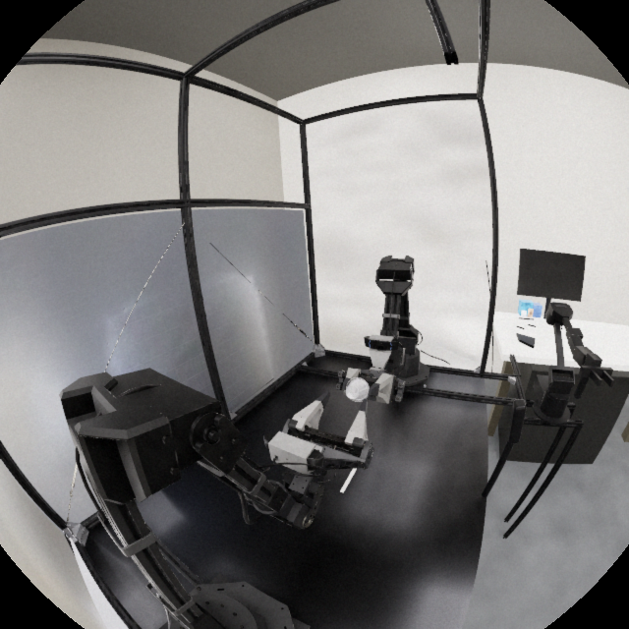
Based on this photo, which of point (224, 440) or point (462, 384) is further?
point (462, 384)

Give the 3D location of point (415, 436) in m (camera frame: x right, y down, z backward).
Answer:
(0.279, 0.339, -0.655)

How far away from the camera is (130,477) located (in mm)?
101

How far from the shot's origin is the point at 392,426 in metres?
0.713

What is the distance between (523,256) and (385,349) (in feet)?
4.558

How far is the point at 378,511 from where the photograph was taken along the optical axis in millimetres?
448

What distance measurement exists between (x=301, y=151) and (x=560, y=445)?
206.8 centimetres

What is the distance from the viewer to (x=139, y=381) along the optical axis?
0.155m

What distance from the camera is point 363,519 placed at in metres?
0.434

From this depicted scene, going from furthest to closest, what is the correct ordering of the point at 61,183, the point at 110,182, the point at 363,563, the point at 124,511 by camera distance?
the point at 110,182 → the point at 61,183 → the point at 363,563 → the point at 124,511

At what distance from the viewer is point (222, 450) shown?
139mm

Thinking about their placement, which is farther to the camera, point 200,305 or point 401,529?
point 200,305

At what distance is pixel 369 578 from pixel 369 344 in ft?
1.705

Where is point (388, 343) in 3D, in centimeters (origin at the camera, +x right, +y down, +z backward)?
(17.5, 6.8, -61.4)

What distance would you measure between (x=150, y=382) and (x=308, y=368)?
3.024 feet

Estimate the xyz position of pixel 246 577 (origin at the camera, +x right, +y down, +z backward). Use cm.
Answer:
(-12.4, 47.8, -30.9)

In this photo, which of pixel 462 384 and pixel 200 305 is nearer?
pixel 200 305

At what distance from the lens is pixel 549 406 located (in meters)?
0.566

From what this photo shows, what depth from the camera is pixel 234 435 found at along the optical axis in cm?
14.8

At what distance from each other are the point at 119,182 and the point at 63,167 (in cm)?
38.8

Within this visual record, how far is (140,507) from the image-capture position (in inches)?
16.89

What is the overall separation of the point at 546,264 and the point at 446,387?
1.196 metres

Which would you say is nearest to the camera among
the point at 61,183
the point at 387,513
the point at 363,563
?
the point at 363,563
